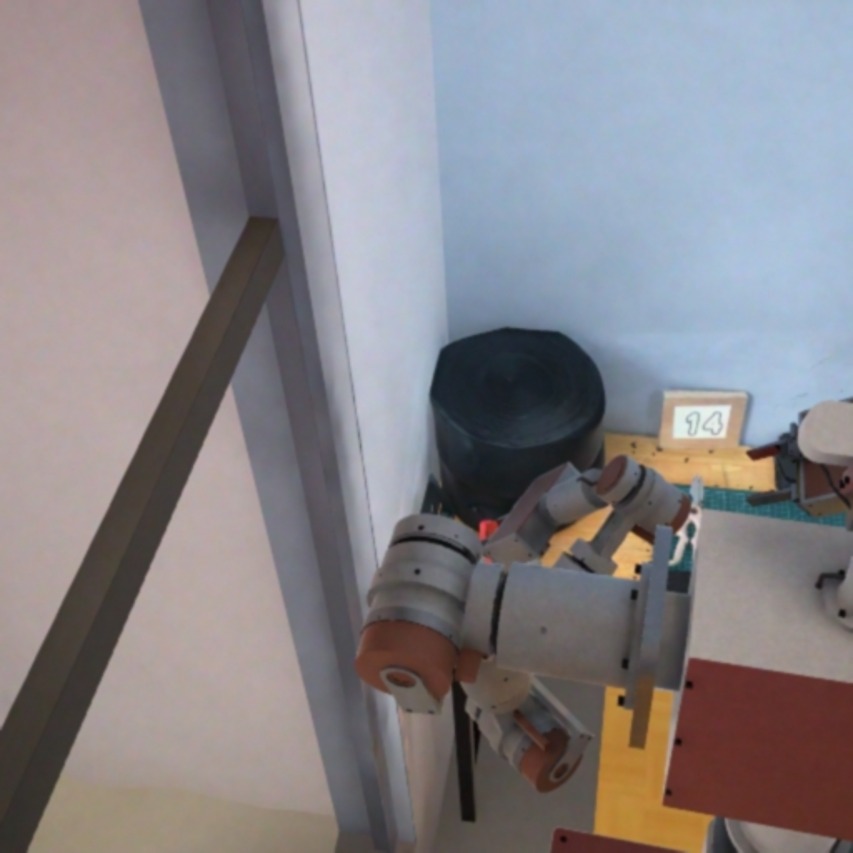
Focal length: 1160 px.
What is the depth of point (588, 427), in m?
1.718
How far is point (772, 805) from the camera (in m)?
1.086
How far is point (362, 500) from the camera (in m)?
1.421
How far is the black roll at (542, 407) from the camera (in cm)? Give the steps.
Actual size: about 26.5 cm
Endpoints: (434, 423), (606, 398)
Apparent size = sqrt((606 - 434)^2 + (423 - 398)^2) = 174 px
Distance from the camera = focal length * actual size / apparent size = 1160 * 26.5 / 174 = 176.7 cm
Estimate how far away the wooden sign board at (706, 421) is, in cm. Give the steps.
Actual size: about 13.6 cm
Endpoints: (659, 419), (742, 423)
Apparent size = sqrt((742 - 659)^2 + (423 - 419)^2) = 83 px
Distance from the camera = focal length * actual size / apparent size = 1160 * 13.6 / 83 = 190.1 cm
